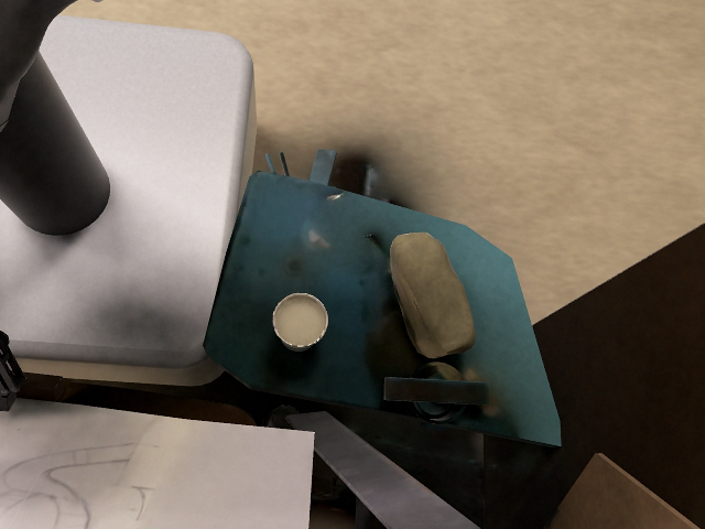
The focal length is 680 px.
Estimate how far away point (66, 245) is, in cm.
91.1
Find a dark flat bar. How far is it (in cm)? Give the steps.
Location: (412, 391)
Endpoints: (384, 388), (489, 393)
Apparent size = sqrt((489 - 384)**2 + (393 - 388)**2) = 105 px
Physical size ~ 12.3 cm
Distance = focal length * physical size / apparent size = 680 * 12.3 / 105 = 79.7 cm
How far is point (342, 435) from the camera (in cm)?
67.9
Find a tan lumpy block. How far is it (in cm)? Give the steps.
Location: (425, 268)
Endpoints: (411, 232), (449, 354)
Apparent size = sqrt((449 - 411)**2 + (354 - 232)**2) = 128 px
Physical size ~ 15.1 cm
Distance = focal length * physical size / apparent size = 680 * 15.1 / 128 = 80.2 cm
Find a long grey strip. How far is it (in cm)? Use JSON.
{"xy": [382, 483], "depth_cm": 52.2}
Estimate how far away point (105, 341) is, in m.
0.879
